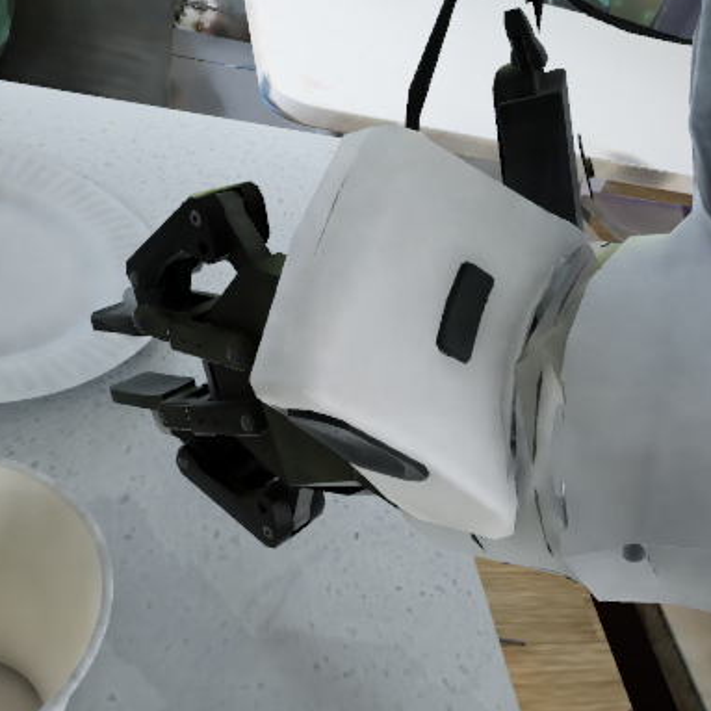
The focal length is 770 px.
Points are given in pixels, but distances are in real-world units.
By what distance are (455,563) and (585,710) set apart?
116.2 cm

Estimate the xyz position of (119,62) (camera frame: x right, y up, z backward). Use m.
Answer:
(-0.452, 0.564, -1.444)

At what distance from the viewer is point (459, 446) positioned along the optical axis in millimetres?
161

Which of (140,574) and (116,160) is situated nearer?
(140,574)

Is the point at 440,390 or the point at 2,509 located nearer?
the point at 440,390

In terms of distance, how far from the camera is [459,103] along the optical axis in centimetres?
121.8

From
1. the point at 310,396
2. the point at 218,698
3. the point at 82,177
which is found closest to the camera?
the point at 310,396

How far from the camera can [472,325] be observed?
16.1cm

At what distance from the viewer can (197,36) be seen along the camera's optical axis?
182.6 centimetres

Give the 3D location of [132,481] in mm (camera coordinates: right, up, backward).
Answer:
(-105, -59, -365)

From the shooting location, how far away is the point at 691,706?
56.9 cm

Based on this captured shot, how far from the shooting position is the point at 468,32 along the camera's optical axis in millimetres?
1474

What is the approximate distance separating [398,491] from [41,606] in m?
0.147

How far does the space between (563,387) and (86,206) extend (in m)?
0.399

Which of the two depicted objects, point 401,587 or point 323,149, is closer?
point 401,587

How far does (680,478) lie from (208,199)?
16.8 cm

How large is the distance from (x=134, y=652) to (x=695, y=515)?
0.240m

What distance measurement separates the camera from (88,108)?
582mm

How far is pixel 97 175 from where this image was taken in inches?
20.66

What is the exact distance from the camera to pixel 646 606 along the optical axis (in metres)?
0.623

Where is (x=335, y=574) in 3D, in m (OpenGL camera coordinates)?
(-0.010, -0.100, -0.361)

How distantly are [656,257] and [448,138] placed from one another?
1.025 metres

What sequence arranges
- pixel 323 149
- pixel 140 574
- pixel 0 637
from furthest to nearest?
pixel 323 149 > pixel 140 574 > pixel 0 637
